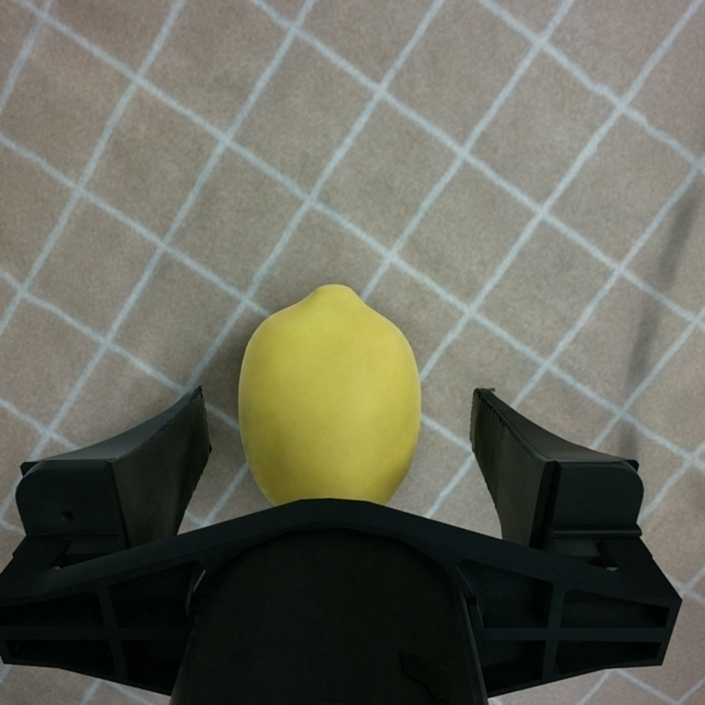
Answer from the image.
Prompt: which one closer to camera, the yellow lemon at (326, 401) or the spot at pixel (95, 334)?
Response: It looks like the yellow lemon at (326, 401) is nearer.

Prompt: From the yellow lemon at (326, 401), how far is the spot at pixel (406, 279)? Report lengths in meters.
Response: The distance is about 0.077 m.

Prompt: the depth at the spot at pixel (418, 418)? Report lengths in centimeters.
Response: Roughly 19.4 cm from the viewpoint.

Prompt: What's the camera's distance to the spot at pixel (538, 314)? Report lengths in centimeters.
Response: 22.3 cm.

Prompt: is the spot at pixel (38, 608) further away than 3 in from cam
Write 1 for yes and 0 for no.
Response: 1

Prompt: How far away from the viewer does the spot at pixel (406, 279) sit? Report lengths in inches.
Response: Estimated at 8.7 in.

